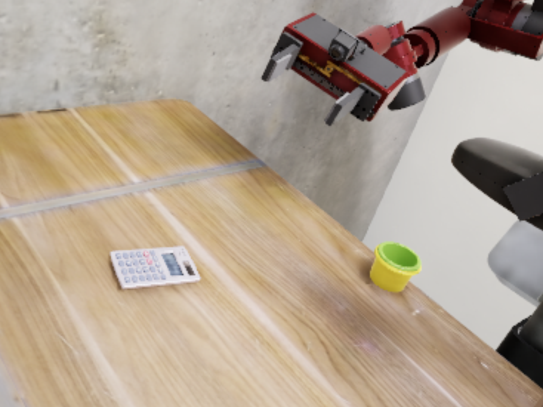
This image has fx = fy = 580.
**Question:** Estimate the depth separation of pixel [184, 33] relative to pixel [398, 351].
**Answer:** 31 cm.

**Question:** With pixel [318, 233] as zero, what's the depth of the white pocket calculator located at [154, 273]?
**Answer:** -17 cm.

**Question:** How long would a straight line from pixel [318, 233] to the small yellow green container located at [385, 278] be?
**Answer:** 11 cm.

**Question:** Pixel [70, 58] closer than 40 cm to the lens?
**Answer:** No.

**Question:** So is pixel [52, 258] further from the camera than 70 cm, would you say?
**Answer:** No.

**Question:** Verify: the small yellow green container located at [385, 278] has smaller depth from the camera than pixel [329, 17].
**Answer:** Yes.

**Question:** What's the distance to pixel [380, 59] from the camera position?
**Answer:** 74 cm.

